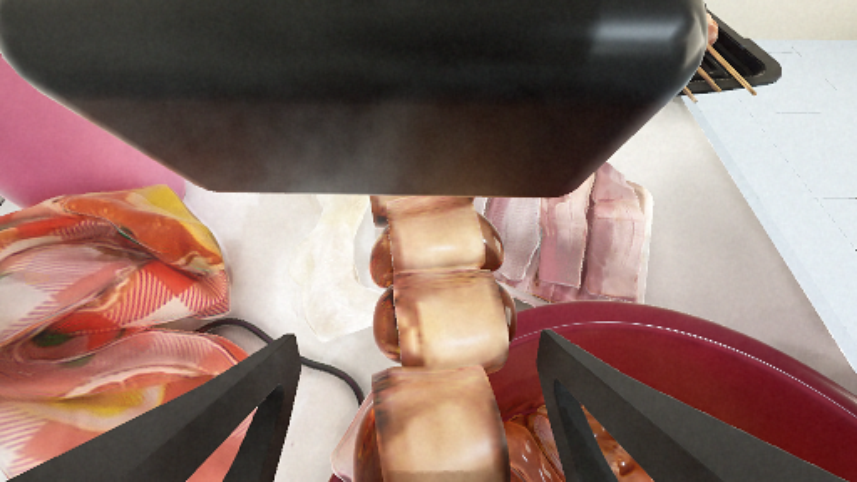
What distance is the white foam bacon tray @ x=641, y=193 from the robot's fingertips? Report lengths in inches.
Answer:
Roughly 12.3 inches
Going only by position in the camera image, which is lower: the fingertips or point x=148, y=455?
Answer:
Point x=148, y=455
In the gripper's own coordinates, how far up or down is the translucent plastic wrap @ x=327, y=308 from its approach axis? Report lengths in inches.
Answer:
Down: 3.1 inches
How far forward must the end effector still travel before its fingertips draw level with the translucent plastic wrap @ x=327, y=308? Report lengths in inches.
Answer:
Roughly 5.2 inches
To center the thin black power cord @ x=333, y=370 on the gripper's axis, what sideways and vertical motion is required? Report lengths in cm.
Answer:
Left: 6.3 centimetres / down: 11.9 centimetres
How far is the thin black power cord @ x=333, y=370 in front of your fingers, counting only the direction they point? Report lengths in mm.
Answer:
Roughly 111 millimetres
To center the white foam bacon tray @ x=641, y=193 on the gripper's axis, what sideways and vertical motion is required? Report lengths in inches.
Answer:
Right: 8.1 inches / down: 1.1 inches
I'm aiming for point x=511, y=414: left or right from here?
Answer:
Right
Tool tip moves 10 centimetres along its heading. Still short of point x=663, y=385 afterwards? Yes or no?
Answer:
No
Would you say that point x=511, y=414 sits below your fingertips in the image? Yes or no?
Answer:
Yes
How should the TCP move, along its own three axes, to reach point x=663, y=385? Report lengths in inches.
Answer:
Right: 5.5 inches / down: 3.5 inches / forward: 2.5 inches
